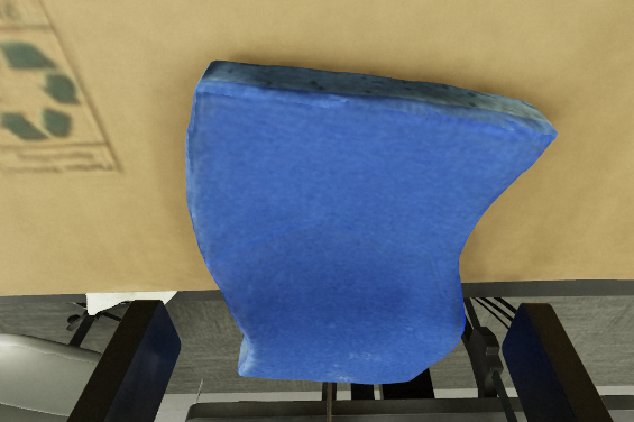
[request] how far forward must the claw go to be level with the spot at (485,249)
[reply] Approx. 10mm
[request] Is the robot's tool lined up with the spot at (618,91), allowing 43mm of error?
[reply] No
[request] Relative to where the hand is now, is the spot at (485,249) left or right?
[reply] Right
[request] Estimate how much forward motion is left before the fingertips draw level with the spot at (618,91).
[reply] Approx. 8mm
